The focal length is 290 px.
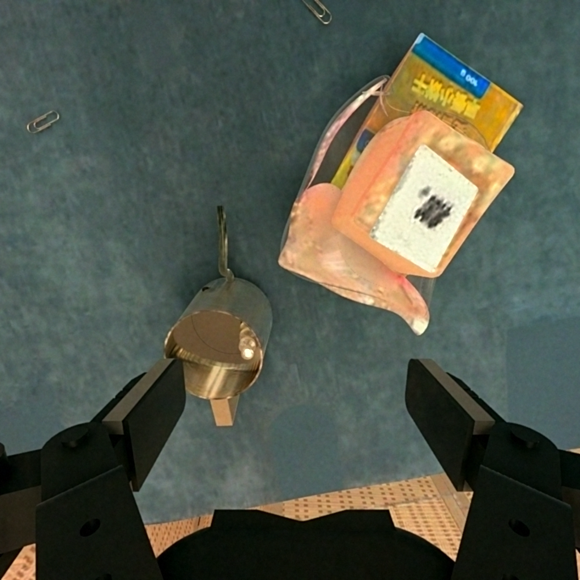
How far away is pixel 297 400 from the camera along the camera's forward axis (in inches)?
11.47

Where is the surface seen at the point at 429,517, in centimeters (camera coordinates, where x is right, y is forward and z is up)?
(36.8, 76.7, -60.2)

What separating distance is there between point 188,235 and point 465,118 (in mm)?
225

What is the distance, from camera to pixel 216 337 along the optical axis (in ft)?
0.885

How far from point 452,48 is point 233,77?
16.6 cm

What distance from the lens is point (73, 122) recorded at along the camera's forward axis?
0.745ft

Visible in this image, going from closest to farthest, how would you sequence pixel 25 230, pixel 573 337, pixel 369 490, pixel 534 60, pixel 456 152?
pixel 456 152, pixel 534 60, pixel 25 230, pixel 573 337, pixel 369 490

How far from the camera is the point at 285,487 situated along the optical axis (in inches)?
12.53

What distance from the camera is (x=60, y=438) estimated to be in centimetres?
6.4

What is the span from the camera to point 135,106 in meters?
0.225

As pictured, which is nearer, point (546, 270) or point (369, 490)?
point (546, 270)

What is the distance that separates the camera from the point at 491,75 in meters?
0.222

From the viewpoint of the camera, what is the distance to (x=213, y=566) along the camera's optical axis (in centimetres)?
4.2

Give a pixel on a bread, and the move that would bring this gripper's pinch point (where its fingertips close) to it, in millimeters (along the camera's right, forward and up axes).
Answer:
[383,175], offset (52, 51, 100)

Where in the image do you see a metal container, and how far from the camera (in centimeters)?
(208, 316), 26.5 centimeters

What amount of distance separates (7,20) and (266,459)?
42.8 centimetres

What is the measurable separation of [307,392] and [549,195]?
0.903ft

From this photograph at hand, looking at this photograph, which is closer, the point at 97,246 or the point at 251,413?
the point at 97,246

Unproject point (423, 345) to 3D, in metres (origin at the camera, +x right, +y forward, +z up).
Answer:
(0.128, 0.278, -0.053)
